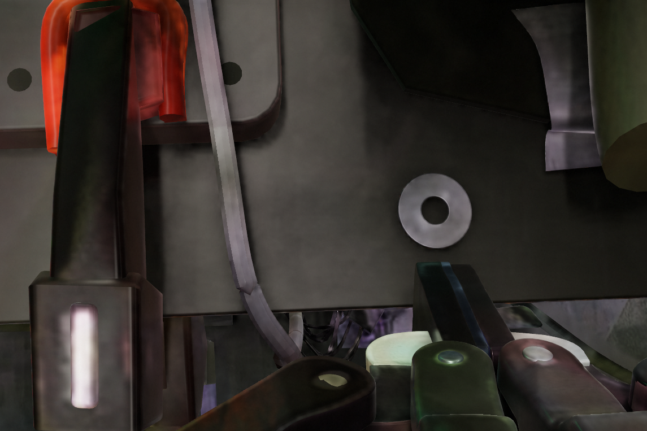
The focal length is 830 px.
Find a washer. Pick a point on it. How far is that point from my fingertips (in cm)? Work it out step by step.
Where the fingertips would meet: pixel (435, 309), depth ≈ 16.9 cm
Washer: pixel (427, 190), depth ≈ 20.8 cm
Ahead = object depth - fingertip depth = 20.8 - 16.9 = 3.9 cm
Right of the fingertips ≈ 0.4 cm
Down from the fingertips ≈ -2.6 cm
Straight-line distance = √(ahead² + right² + down²) = √(3.9² + 0.4² + (-2.6)²) = 4.7 cm
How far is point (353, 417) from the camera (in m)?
0.11
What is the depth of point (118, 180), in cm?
16.9
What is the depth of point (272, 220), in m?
0.21
